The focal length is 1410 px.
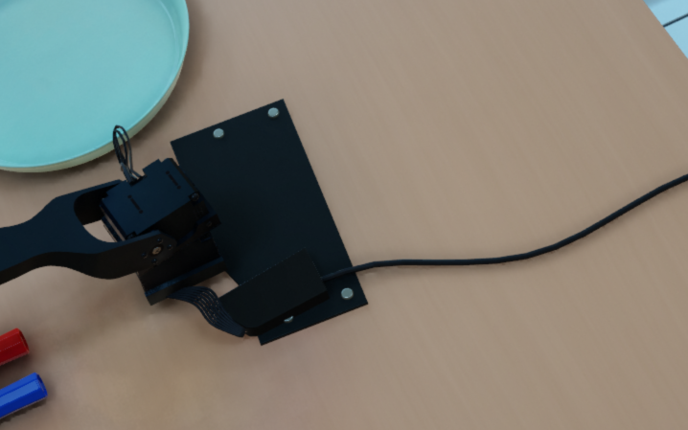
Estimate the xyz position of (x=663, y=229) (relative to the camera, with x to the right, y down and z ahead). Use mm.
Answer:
(179, 8, 790)

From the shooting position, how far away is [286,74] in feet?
2.909

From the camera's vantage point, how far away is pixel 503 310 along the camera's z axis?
0.780 m

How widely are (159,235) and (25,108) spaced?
0.204m

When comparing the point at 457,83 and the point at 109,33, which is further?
the point at 109,33

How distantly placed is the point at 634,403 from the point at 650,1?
3.703 feet

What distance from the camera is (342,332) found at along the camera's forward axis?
788mm

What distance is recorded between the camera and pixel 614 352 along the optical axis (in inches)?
29.80

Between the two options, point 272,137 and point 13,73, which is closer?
point 272,137

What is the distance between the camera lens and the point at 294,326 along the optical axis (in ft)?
2.595

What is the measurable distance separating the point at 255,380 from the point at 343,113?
182 millimetres

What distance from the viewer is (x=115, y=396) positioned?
78.9 centimetres

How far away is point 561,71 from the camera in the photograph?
0.856m

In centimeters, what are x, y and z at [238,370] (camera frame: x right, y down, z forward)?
(-5.9, 8.6, 78.6)

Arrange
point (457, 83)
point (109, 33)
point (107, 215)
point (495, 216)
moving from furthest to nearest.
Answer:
point (109, 33) > point (457, 83) > point (495, 216) > point (107, 215)

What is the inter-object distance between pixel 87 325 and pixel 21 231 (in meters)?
0.112

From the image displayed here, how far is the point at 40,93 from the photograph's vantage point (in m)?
0.904

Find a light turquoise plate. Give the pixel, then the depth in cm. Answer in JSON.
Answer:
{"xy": [38, 40], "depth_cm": 92.7}
